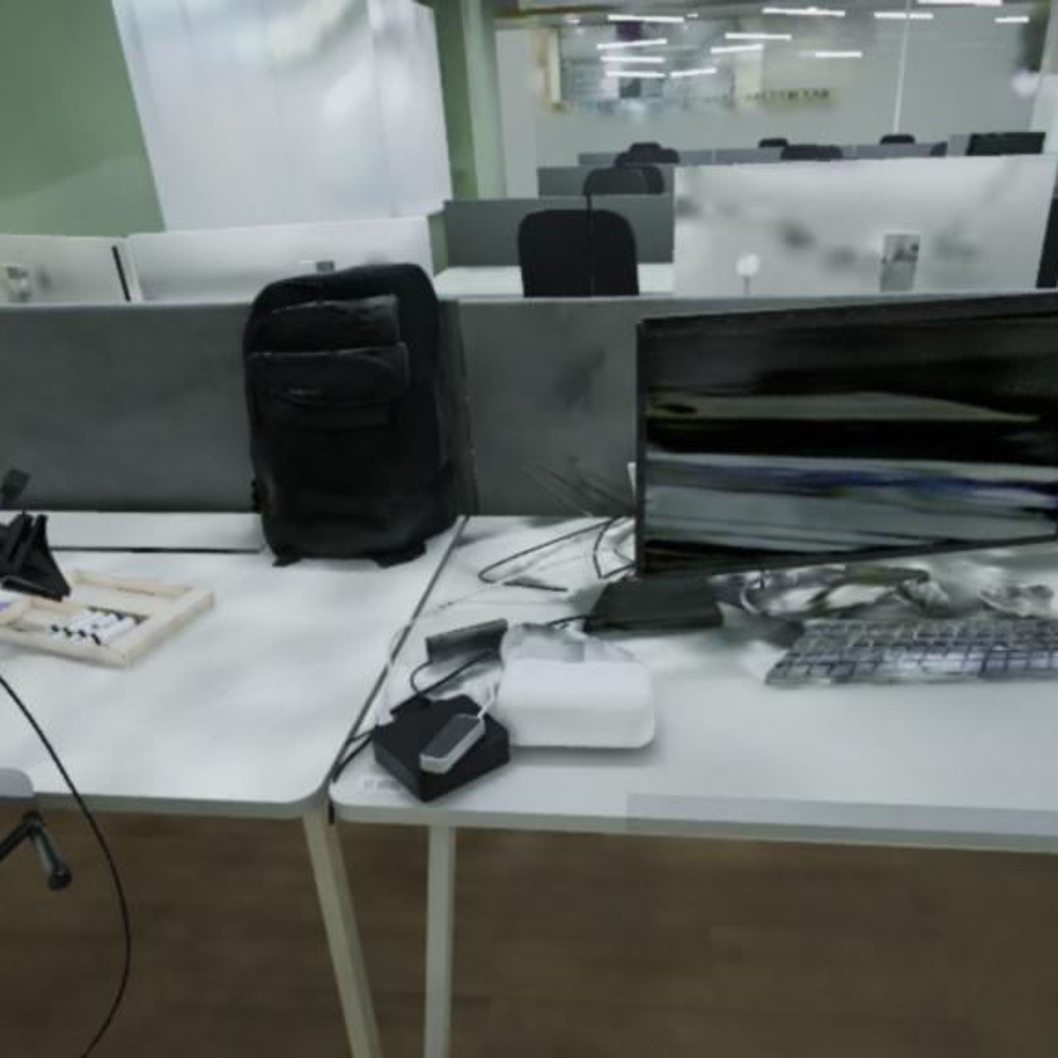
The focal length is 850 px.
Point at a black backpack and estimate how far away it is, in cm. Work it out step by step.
Pixel: (386, 421)
Endpoints: (334, 270), (361, 560)
Size in the image = sqrt((361 - 334)^2 + (560 - 270)^2) = 291 px
Physical size ≈ 47.8 cm
Distance from the camera = focal length * physical size / size in the image = 850 * 47.8 / 291 = 139.6 cm
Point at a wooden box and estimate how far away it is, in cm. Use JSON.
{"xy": [160, 607], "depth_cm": 133.8}
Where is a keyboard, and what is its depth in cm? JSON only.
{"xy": [886, 647], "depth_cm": 114.5}
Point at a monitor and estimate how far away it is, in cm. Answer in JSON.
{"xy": [900, 412], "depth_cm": 111.3}
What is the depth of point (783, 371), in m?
1.08
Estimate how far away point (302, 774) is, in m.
0.98
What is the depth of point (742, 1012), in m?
1.46
